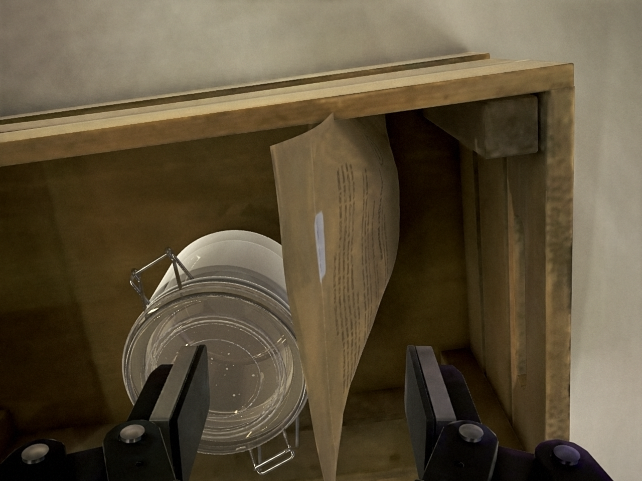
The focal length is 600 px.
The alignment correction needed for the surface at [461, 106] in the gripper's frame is 0.06 m right and 0.06 m up.
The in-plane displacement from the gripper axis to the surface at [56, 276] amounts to 0.16 m left and 0.05 m down.
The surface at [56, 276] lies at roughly 0.38 m from the camera.
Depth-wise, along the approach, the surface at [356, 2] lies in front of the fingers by 0.21 m.
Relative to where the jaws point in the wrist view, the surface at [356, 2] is 0.11 m up.
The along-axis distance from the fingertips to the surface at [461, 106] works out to 0.10 m.
